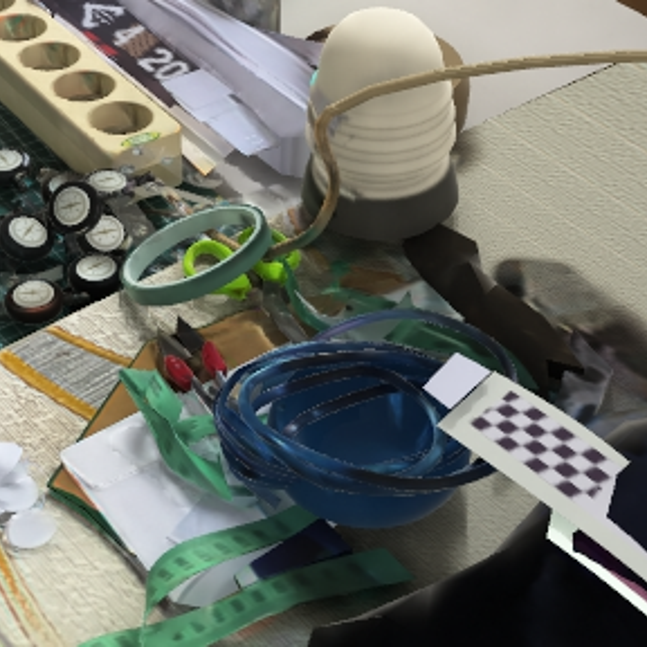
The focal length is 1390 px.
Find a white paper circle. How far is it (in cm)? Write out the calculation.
Position in the image: (16, 533)
Opposite edges: (7, 527), (56, 527)
Size in the image = 56 - 7 = 49 px
Real size ≈ 2.2 cm
Depth = focal length × real size / size in the image = 1390 × 2.2 / 49 = 62.4 cm
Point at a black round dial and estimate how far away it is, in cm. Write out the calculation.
Position in the image: (39, 241)
Opposite edges: (0, 246), (53, 234)
Size in the image = √((53 - 0)² + (246 - 234)²) = 54 px
Real size ≈ 3.2 cm
Depth = focal length × real size / size in the image = 1390 × 3.2 / 54 = 82.4 cm
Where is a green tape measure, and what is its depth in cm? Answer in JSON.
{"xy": [165, 578], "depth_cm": 60.5}
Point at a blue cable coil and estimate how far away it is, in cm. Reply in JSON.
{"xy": [351, 448], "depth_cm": 67.5}
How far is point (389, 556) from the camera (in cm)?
62.9
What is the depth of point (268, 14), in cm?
95.2
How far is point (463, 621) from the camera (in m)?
0.549
